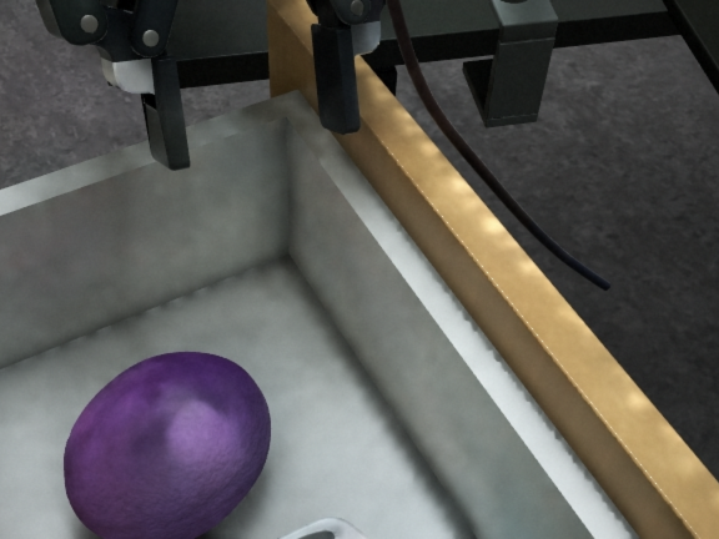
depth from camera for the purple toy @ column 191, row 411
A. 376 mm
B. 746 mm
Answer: A. 376 mm
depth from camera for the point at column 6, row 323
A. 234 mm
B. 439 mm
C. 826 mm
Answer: B. 439 mm
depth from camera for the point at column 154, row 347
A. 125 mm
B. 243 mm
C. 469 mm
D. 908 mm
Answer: C. 469 mm
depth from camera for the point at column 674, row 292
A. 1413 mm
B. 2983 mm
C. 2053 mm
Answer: A. 1413 mm
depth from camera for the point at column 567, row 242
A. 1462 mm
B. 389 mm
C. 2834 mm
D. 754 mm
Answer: A. 1462 mm
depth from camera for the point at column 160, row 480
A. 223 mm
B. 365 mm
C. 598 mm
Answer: B. 365 mm
